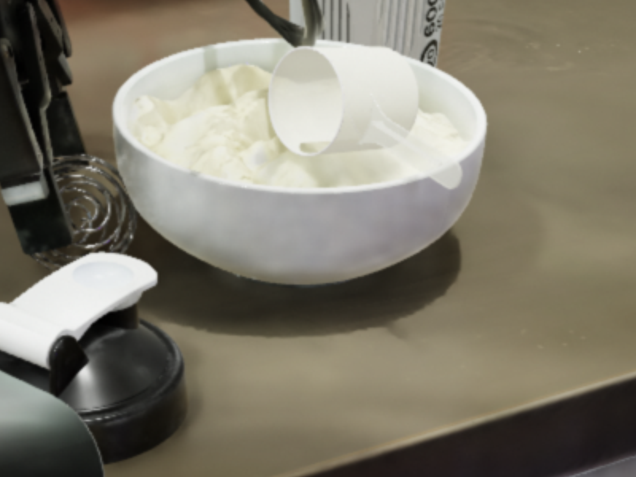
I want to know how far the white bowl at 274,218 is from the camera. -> 97.7 cm.
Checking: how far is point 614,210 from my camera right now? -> Point 614,210 sits about 112.2 cm away.
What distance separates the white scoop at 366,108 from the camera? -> Approximately 99.2 cm.
